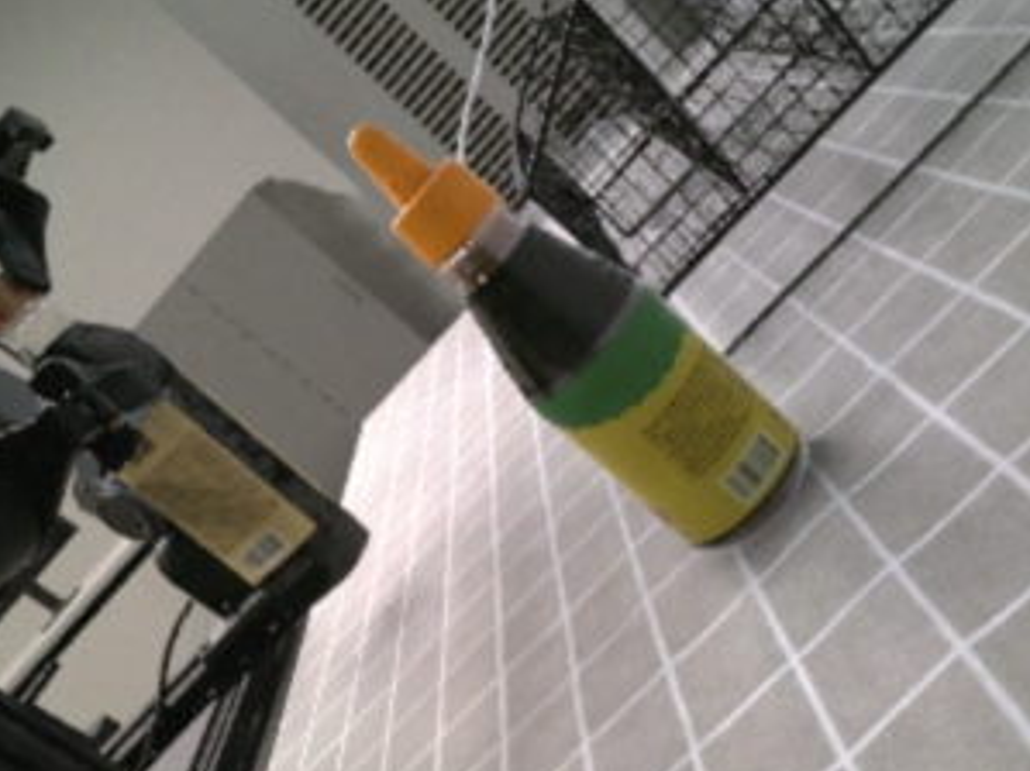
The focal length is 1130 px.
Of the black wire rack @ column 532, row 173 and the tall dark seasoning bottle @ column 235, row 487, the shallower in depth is the black wire rack.
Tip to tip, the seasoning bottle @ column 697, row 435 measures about 13.4 centimeters.
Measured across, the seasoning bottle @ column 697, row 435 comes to 5.3 centimeters.
